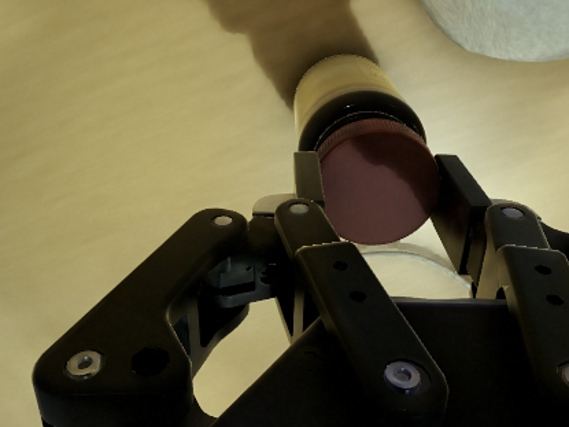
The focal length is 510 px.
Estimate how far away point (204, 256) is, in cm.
10.7
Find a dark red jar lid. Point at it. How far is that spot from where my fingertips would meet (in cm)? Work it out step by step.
Where the fingertips would meet: at (370, 179), depth ≈ 17.2 cm
Dark red jar lid: at (379, 203), depth ≈ 16.2 cm
Forward = object depth − fingertip depth = 16.2 − 17.2 = -1.0 cm
Right of the fingertips ≈ 0.1 cm
Down from the fingertips ≈ 0.7 cm
Straight-line distance = √(forward² + right² + down²) = √((-1.0)² + 0.1² + 0.7²) = 1.2 cm
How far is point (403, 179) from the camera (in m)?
0.158
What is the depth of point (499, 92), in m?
0.245
